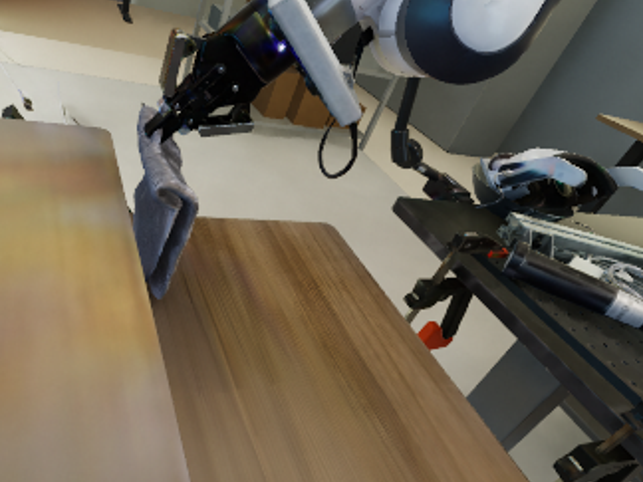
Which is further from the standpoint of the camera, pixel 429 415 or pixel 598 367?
pixel 598 367

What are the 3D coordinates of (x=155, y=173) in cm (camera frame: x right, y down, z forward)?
(-15.9, -6.4, 42.0)

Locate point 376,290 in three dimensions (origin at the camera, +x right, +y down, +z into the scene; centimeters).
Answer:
(6.7, 7.0, 72.3)

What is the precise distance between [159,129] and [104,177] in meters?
0.077

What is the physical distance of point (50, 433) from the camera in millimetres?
241

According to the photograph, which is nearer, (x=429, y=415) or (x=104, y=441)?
(x=104, y=441)

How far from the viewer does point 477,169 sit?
0.982 m

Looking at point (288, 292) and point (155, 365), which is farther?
point (288, 292)

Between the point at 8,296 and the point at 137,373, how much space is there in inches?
4.36

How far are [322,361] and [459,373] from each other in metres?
1.381

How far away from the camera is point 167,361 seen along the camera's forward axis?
1.528 ft

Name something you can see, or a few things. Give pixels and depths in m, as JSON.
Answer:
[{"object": "gray cloth", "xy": [161, 163], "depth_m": 0.432}, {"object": "black cylinder", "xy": [556, 282], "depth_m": 0.689}, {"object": "headset", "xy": [536, 167], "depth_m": 0.810}]

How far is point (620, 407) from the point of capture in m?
0.593

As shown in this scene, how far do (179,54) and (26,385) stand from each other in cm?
31.2

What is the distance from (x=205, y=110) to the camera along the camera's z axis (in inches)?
18.18

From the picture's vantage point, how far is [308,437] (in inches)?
18.65

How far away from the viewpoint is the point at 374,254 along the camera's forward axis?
226.2cm

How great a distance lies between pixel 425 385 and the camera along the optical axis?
0.605 metres
